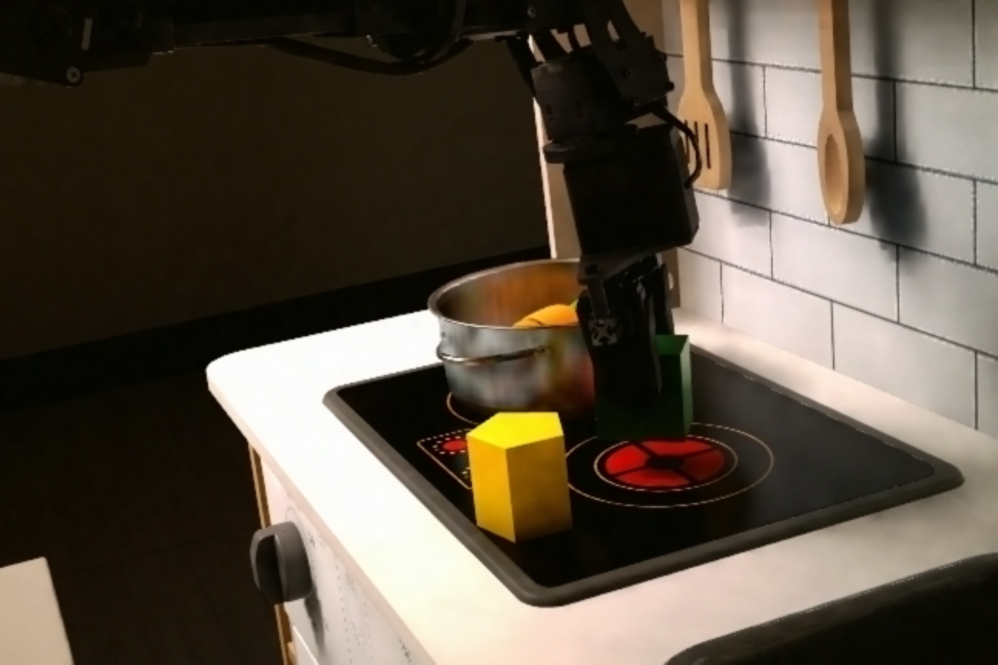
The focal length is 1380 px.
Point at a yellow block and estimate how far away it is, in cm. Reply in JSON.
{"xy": [517, 454], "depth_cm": 52.9}
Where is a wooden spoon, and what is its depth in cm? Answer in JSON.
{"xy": [838, 119], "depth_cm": 60.2}
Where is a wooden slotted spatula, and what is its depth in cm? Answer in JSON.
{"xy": [697, 104], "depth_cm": 71.2}
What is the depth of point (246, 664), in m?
1.573
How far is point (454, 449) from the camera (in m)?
0.638
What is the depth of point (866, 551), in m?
0.504
